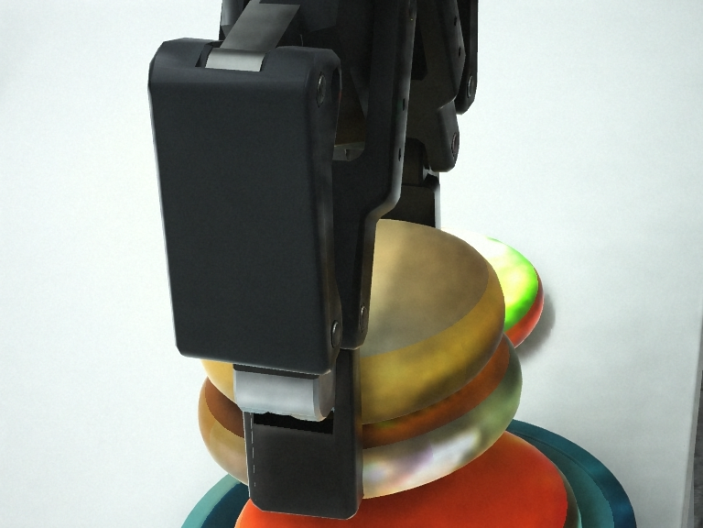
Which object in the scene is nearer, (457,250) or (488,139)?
(457,250)

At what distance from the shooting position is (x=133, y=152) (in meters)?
0.697

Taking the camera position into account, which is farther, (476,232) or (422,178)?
(476,232)

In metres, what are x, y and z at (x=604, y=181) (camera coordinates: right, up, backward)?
(0.072, 0.023, -0.648)

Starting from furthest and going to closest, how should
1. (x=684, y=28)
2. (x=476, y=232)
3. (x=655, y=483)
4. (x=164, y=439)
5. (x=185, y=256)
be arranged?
(x=684, y=28)
(x=476, y=232)
(x=164, y=439)
(x=655, y=483)
(x=185, y=256)

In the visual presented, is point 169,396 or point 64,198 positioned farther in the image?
point 64,198

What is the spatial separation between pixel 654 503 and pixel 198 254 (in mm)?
158

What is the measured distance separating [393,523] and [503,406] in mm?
33

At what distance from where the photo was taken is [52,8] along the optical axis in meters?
0.817

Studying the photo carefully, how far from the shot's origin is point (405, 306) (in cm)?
44.3

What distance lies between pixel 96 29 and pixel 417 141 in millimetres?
334

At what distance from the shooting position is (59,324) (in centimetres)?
60.2

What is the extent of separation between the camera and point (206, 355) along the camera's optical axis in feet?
1.302

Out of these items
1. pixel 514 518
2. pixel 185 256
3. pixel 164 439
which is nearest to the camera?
pixel 185 256

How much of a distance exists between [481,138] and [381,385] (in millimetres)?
260

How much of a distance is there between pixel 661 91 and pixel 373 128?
0.307 metres

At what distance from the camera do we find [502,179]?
65.6 cm

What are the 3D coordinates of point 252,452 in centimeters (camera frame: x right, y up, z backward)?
(-1.9, -3.6, -43.4)

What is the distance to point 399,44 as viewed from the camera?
16.12 inches

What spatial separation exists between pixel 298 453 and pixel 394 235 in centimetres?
6.1

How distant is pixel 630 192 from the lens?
641 millimetres

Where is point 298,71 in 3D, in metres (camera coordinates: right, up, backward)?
(-0.008, 0.031, -0.365)

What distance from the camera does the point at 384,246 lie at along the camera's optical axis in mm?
468
